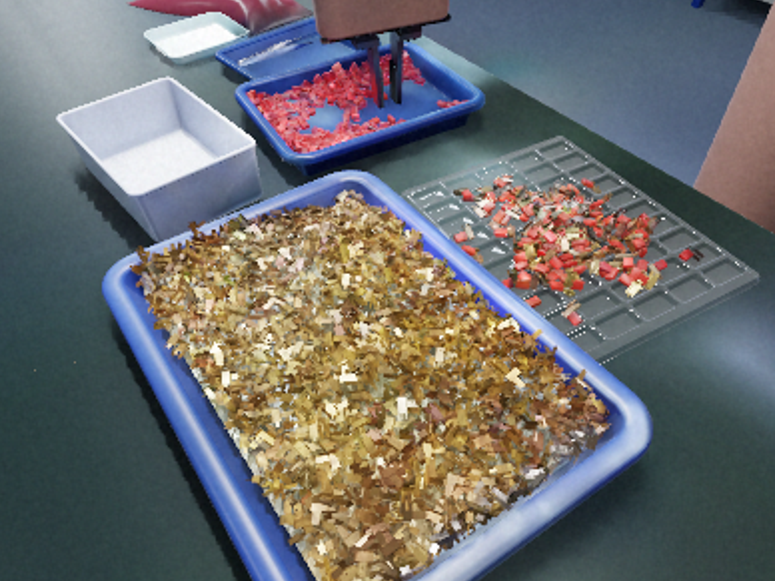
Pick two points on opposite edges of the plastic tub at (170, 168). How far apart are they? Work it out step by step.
Physical span ≈ 14.3 cm
Edges: (102, 183), (231, 123)
Apparent span = sqrt((231 - 102)^2 + (183 - 123)^2) = 142 px
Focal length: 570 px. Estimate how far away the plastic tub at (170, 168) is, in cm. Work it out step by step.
Distance = focal length * physical span / apparent span = 570 * 14.3 / 142 = 57.4 cm
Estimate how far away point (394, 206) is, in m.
0.506
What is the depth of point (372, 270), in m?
0.451
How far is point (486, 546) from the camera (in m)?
0.313
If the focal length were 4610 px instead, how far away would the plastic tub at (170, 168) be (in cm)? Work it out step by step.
Distance = focal length * physical span / apparent span = 4610 * 14.3 / 142 = 464.2 cm
